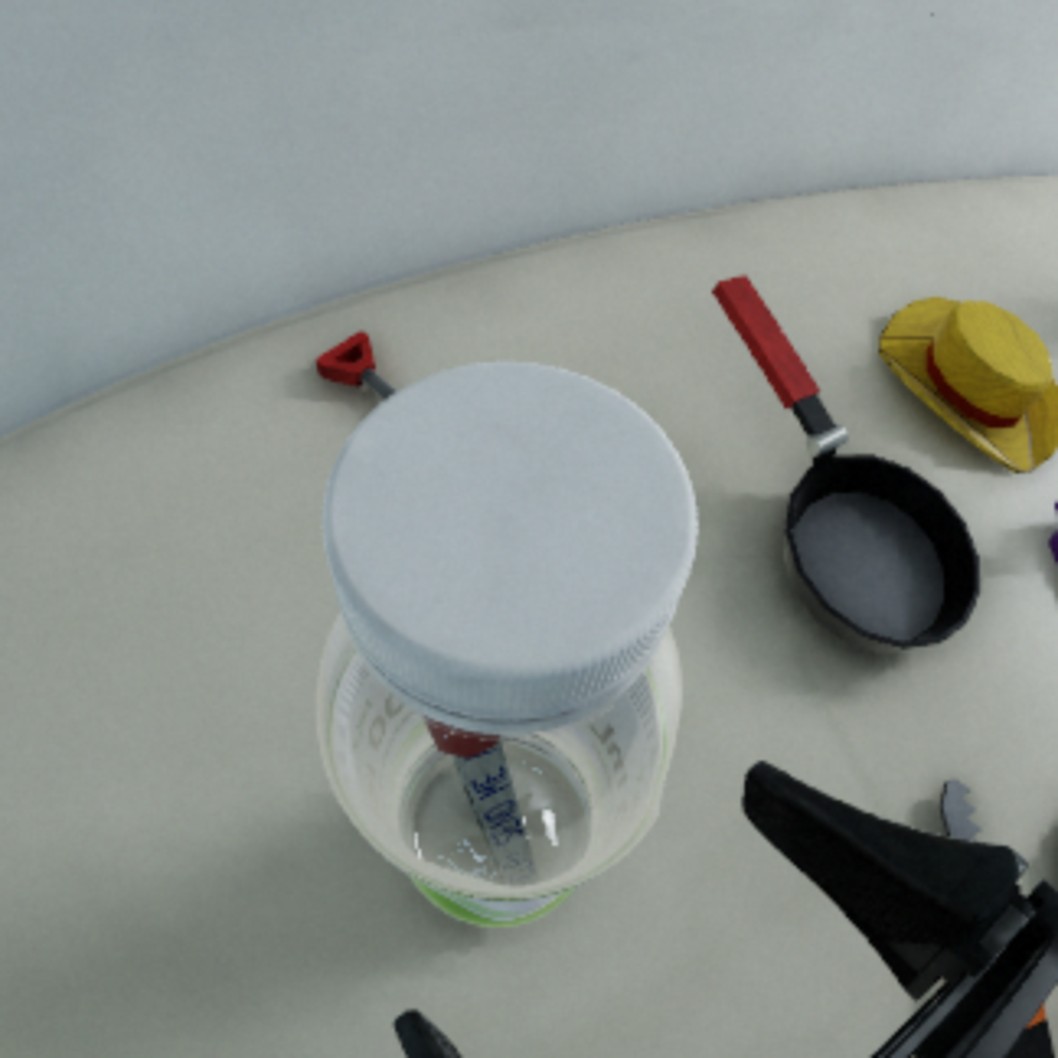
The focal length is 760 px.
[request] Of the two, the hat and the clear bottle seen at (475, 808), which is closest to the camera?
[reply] the clear bottle
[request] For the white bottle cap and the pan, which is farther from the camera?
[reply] the pan
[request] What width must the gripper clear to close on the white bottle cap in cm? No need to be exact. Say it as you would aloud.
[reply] four centimetres
